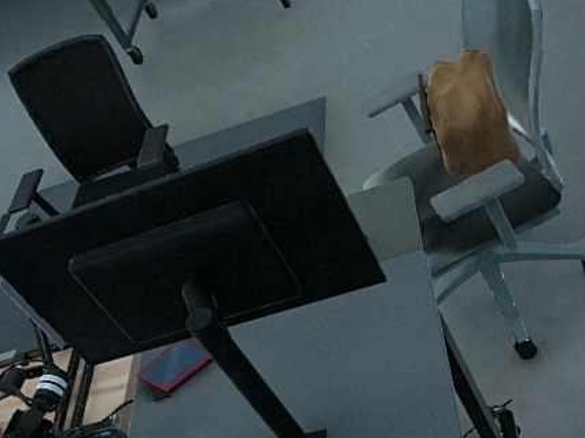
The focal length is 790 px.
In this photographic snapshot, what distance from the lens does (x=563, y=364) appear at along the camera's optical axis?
2.45 m

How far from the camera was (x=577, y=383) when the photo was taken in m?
2.39

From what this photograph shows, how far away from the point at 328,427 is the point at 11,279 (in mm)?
596

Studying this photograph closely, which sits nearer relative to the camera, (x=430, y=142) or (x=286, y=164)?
(x=286, y=164)

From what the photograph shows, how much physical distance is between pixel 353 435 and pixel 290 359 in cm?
23.3

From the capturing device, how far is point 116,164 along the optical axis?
3.47 m

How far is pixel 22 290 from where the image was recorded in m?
1.32

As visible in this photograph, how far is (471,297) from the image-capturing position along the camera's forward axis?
2.78m

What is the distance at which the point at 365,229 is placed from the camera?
1.81 metres

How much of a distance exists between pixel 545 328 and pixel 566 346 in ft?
0.32

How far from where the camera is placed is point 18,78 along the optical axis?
126.41 inches

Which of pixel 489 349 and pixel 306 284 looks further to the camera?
pixel 489 349

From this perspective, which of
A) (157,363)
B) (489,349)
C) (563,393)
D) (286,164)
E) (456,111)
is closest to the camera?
(286,164)

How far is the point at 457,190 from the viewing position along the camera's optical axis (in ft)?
6.97

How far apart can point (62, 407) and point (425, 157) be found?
137.1cm

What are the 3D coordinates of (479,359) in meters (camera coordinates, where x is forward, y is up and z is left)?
(2.590, -0.457, -0.612)

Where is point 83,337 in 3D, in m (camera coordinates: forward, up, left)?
(1.403, -0.210, 0.372)
